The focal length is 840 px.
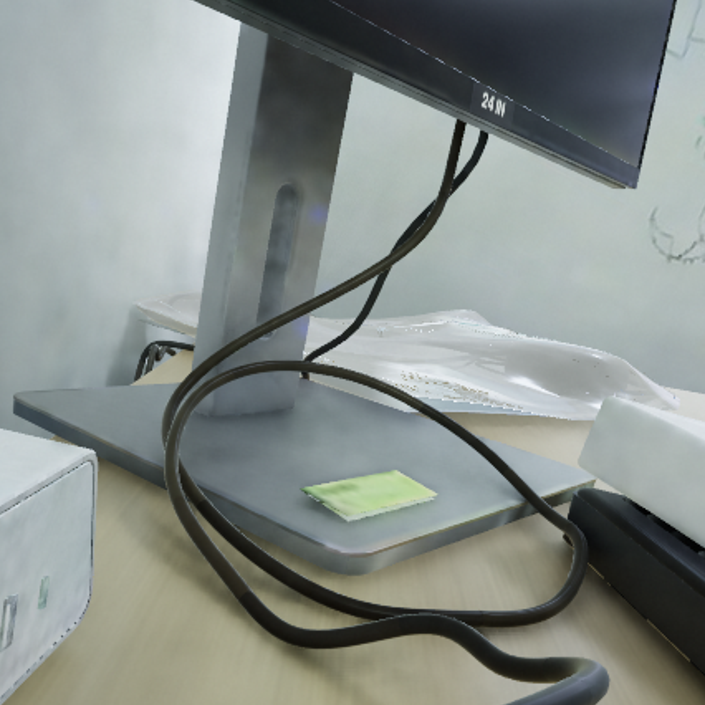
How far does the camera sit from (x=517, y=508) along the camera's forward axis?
39.8 centimetres

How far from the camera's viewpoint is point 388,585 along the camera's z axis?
0.298 meters

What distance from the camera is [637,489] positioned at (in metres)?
0.337

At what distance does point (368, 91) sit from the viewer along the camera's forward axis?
1.135 m

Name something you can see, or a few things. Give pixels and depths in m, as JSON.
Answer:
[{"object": "sticky note", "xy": [333, 495], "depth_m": 0.341}]

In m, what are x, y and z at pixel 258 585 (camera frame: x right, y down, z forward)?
(-0.032, 0.079, 0.275)

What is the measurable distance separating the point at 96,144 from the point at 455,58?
318 millimetres

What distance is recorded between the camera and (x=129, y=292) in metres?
0.738

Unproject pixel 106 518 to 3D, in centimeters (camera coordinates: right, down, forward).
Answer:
(-9.3, 6.3, 30.4)

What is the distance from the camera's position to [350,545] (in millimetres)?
302

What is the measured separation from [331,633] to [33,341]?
0.367 metres

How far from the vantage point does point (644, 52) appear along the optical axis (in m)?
0.585

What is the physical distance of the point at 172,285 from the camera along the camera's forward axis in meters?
0.903
